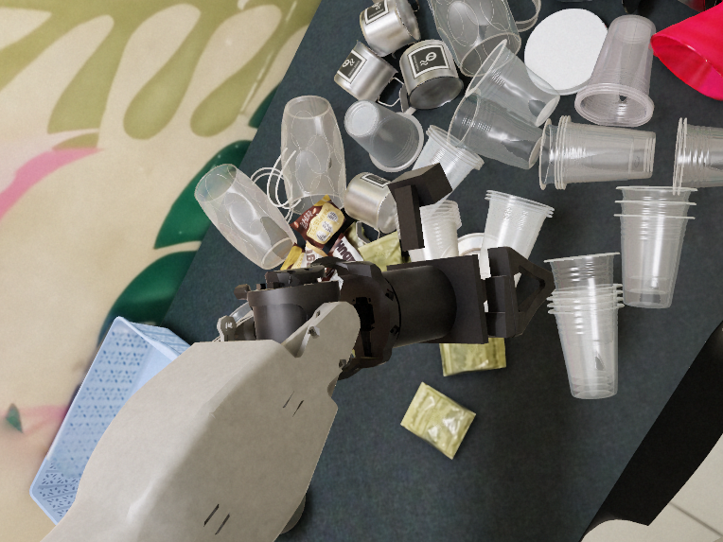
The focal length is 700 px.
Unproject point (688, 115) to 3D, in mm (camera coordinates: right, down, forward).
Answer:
(305, -145, 648)

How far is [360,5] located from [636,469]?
60.5cm

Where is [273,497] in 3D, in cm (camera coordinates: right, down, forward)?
(-4.9, 12.7, 39.1)

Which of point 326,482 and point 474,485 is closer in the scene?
point 474,485

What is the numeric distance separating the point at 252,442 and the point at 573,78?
50.1 centimetres

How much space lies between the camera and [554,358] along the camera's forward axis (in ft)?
2.216

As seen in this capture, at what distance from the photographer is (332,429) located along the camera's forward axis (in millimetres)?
785

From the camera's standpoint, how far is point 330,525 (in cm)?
76.8

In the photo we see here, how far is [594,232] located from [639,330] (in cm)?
10.4

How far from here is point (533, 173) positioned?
0.715m

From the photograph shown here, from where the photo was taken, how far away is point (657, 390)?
2.052ft

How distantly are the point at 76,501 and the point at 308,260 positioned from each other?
0.429m

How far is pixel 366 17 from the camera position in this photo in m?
0.780

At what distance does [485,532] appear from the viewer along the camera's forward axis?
2.239ft

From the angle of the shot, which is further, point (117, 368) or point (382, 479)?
point (117, 368)

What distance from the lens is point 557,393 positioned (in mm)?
669

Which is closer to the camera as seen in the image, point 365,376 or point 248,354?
point 248,354
